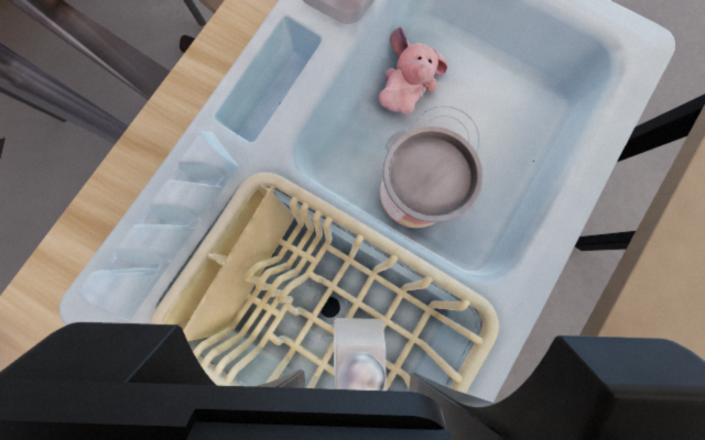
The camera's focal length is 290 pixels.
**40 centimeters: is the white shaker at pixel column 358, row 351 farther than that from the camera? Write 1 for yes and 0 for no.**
0

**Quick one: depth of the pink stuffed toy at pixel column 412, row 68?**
23.1 centimeters.

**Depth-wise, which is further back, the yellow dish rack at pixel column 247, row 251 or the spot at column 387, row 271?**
The spot at column 387, row 271.

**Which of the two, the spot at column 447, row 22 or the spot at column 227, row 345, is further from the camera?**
The spot at column 447, row 22.

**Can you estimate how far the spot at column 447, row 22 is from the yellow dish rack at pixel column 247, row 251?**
26.6 centimeters.

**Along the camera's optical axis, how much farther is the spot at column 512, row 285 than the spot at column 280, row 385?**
8.3 centimeters.

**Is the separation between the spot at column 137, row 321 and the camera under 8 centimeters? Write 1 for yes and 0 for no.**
0

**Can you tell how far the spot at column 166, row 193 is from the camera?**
17.7 centimeters.

